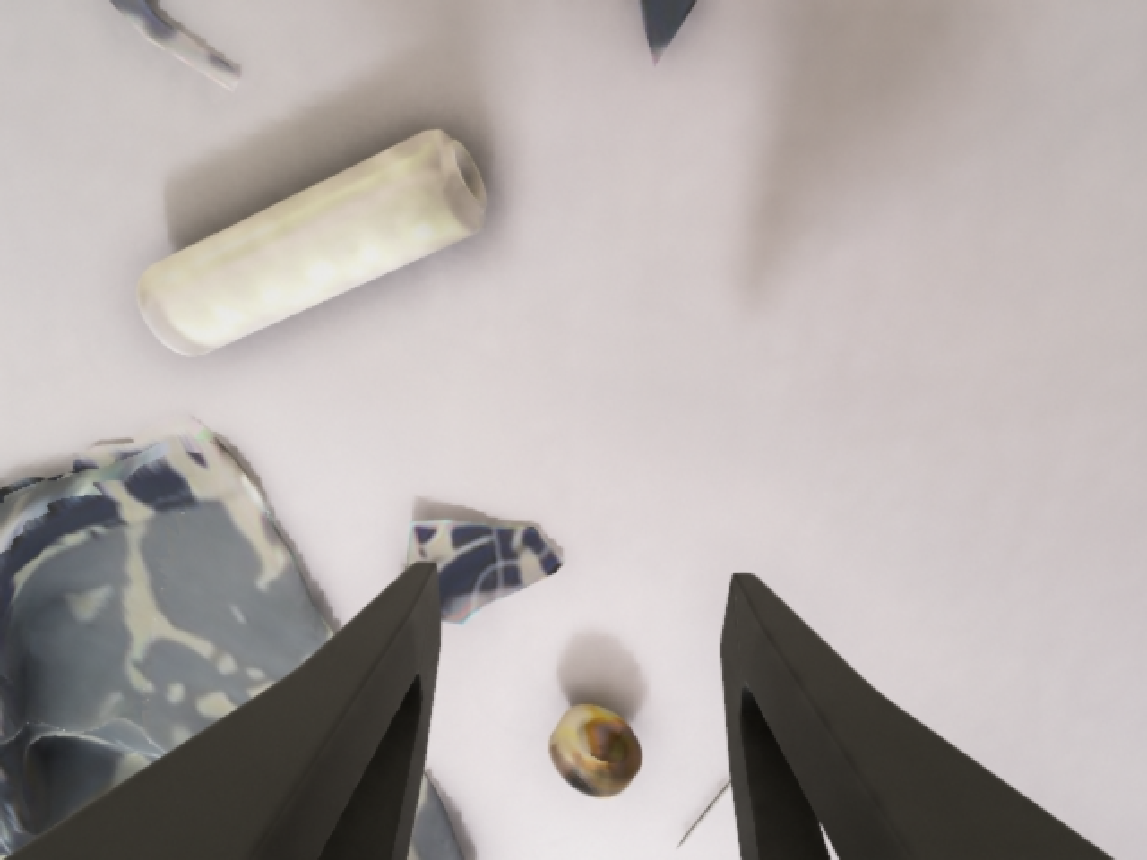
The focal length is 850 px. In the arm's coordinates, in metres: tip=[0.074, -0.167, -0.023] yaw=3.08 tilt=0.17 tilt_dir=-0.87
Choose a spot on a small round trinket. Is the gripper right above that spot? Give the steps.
Small round trinket: pixel (595, 731)
Spot straight below the gripper: (610, 473)
Error right in the image ≈ 0.001 m
Error up in the image ≈ -0.055 m
Image right, in the arm's axes = (cos(yaw), sin(yaw)) = (cos(3.08), sin(3.08)) = (-0.998, 0.062)
Image up, in the arm's axes = (-sin(yaw), cos(yaw)) = (-0.062, -0.998)
Move = error right × image right + error up × image up = 0.001 × (-0.998, 0.062) + (-0.055) × (-0.062, -0.998) = (0.002, 0.055) m
Goal = tip + move = (0.074, -0.167) + (0.002, 0.055) = (0.076, -0.112) m
Distance to move = √(0.002² + 0.055²) = 0.055 m
Lined up (within 0.02 m)? 0.055 ≥ 0.02, so no
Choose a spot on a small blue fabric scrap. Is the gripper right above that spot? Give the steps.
Small blue fabric scrap: pixel (477, 581)
Spot straight below the gripper: (610, 473)
Error right in the image ≈ -0.023 m
Error up in the image ≈ -0.025 m
Image right, in the arm's axes = (cos(yaw), sin(yaw)) = (cos(3.08), sin(3.08)) = (-0.998, 0.062)
Image up, in the arm's axes = (-sin(yaw), cos(yaw)) = (-0.062, -0.998)
Move = error right × image right + error up × image up = -0.023 × (-0.998, 0.062) + (-0.025) × (-0.062, -0.998) = (0.025, 0.024) m
Goal = tip + move = (0.074, -0.167) + (0.025, 0.024) = (0.099, -0.143) m
Distance to move = √(0.025² + 0.024²) = 0.035 m
Lined up (within 0.02 m)? 0.035 ≥ 0.02, so no
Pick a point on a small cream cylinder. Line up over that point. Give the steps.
Small cream cylinder: pixel (388, 201)
Spot straight below the gripper: (610, 473)
Error right in the image ≈ -0.033 m
Error up in the image ≈ 0.048 m
Image right, in the arm's axes = (cos(yaw), sin(yaw)) = (cos(3.08), sin(3.08)) = (-0.998, 0.062)
Image up, in the arm's axes = (-sin(yaw), cos(yaw)) = (-0.062, -0.998)
Move = error right × image right + error up × image up = -0.033 × (-0.998, 0.062) + 0.048 × (-0.062, -0.998) = (0.030, -0.050) m
Goal = tip + move = (0.074, -0.167) + (0.030, -0.050) = (0.104, -0.217) m
Distance to move = √(0.030² + (-0.050)²) = 0.058 m
Lined up before moving (within 0.02 m)? 0.058 ≥ 0.02, so no
